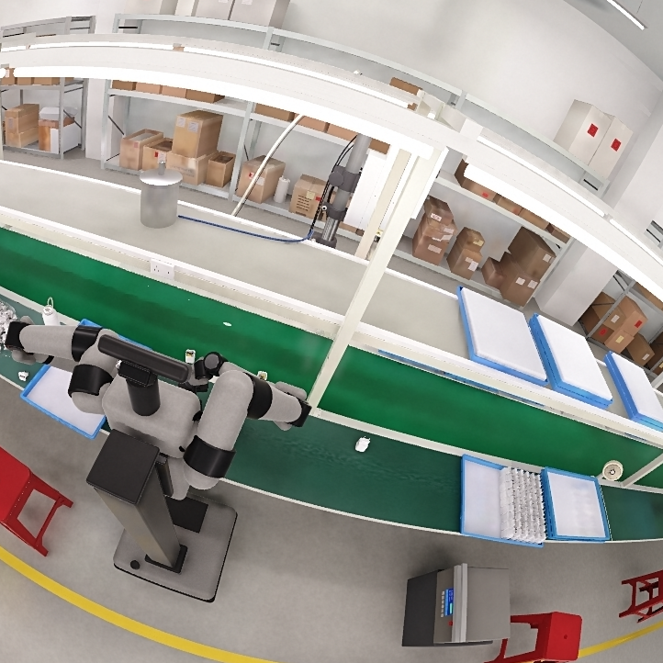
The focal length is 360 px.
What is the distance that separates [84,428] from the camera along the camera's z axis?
3.271 feet

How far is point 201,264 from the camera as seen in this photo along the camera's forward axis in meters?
1.094

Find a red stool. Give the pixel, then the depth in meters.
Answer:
[6, 502], 0.899 meters

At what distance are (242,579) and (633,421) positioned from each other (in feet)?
6.600

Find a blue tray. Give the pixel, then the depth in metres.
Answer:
(93, 436), 0.969 metres

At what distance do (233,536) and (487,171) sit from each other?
1.829 m

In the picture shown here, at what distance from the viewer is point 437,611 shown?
1.250 meters

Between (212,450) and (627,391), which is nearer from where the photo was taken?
(212,450)

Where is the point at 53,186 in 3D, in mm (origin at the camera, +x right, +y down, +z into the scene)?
(-1206, -632, 1166)

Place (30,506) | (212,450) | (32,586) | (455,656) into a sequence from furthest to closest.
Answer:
(455,656) > (30,506) > (32,586) > (212,450)

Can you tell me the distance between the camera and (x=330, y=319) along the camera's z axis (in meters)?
1.097

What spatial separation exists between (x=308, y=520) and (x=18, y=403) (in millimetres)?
1850

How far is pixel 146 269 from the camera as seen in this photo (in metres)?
1.064

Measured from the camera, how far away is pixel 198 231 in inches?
47.83

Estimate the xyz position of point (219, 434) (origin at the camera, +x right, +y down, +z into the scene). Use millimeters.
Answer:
(-212, 195, 643)

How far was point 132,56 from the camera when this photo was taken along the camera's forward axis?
17.44 inches

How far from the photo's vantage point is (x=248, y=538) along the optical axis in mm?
1594

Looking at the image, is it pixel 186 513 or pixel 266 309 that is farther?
pixel 186 513

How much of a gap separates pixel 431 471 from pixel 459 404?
444 mm
